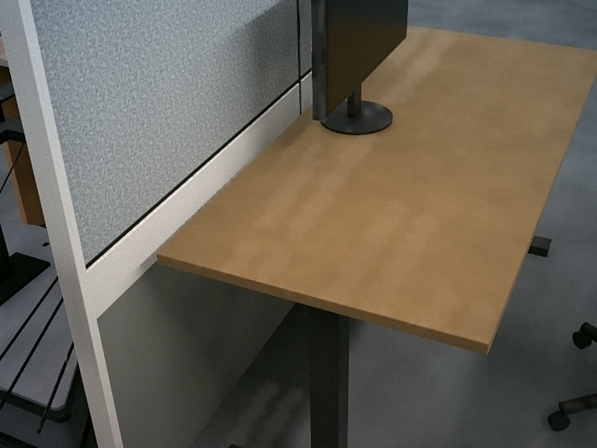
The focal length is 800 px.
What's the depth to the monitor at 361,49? 6.5 ft.
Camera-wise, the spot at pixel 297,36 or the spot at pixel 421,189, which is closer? The spot at pixel 421,189.
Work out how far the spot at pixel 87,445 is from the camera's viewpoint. 6.8 ft.
